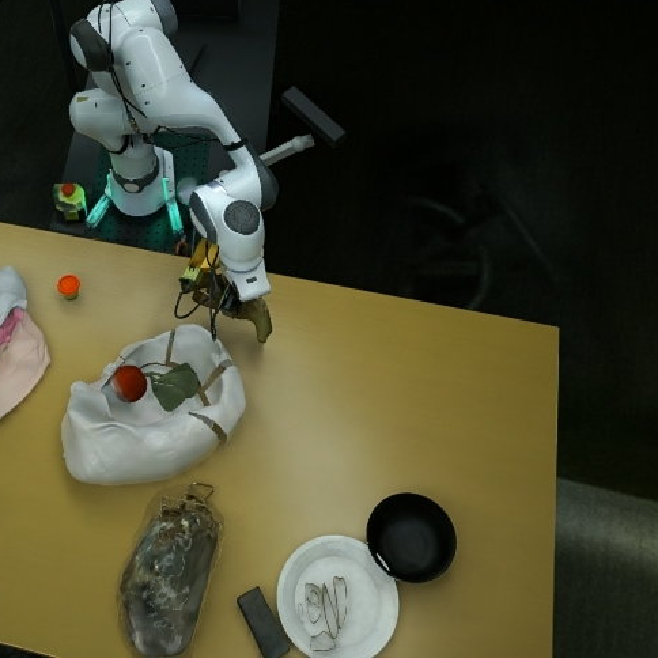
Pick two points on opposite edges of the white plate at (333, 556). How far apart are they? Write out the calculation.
Physical size: about 23.0 cm
Opposite edges: (277, 596), (398, 596)
Apparent size = 398 - 277 = 121 px
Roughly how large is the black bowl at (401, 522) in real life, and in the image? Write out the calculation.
Physical size: about 16.7 cm
Opposite edges: (411, 492), (411, 583)
Apparent size = 583 - 492 = 91 px
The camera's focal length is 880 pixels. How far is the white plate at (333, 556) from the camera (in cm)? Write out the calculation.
Distance = focal length * physical size / apparent size = 880 * 23.0 / 121 = 167.3 cm
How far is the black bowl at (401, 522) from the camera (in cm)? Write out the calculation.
Distance = focal length * physical size / apparent size = 880 * 16.7 / 91 = 161.5 cm
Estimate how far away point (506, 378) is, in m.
1.943
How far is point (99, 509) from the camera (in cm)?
179.8
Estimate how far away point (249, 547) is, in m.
1.749
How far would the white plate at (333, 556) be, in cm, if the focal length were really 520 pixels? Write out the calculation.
Distance = focal length * physical size / apparent size = 520 * 23.0 / 121 = 98.8 cm
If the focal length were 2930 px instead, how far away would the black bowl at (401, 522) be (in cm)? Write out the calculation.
Distance = focal length * physical size / apparent size = 2930 * 16.7 / 91 = 537.7 cm
